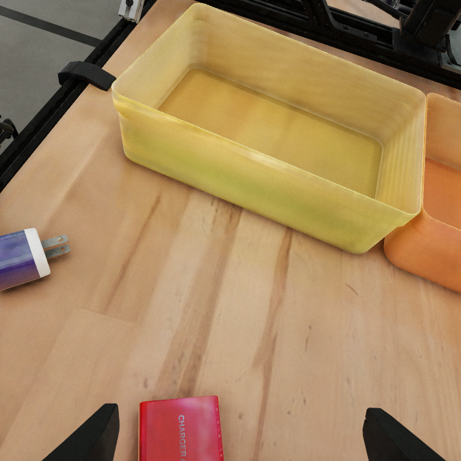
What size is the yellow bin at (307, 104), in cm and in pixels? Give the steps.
Physical span ≈ 26.0 cm
Edges: (130, 65), (421, 186)
Span in the image = √((421 − 130)² + (186 − 65)²) = 315 px
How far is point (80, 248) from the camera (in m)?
0.288
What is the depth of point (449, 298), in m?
0.335
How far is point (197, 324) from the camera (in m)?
0.274
